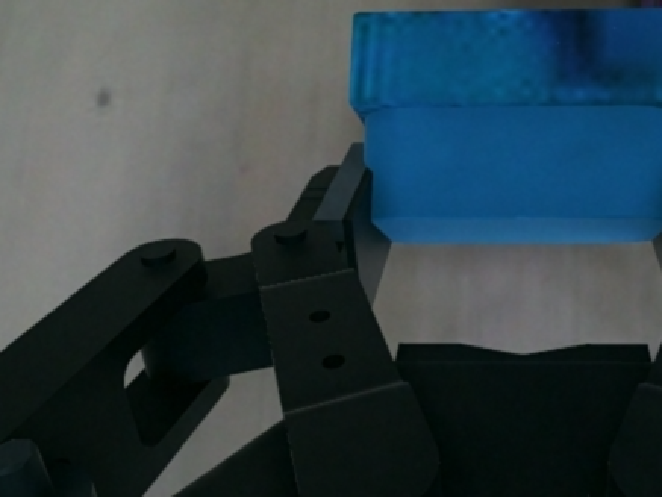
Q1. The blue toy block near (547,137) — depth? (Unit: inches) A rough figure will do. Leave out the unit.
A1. 5

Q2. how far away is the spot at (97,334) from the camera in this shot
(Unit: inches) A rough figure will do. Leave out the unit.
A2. 4

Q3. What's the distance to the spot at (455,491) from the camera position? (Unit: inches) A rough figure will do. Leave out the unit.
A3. 3

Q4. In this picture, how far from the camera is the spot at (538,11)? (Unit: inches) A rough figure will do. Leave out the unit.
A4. 5

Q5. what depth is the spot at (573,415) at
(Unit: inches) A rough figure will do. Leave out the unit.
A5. 3

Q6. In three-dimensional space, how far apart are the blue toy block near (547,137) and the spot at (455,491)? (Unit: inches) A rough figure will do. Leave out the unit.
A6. 3

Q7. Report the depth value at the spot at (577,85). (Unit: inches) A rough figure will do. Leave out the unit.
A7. 5

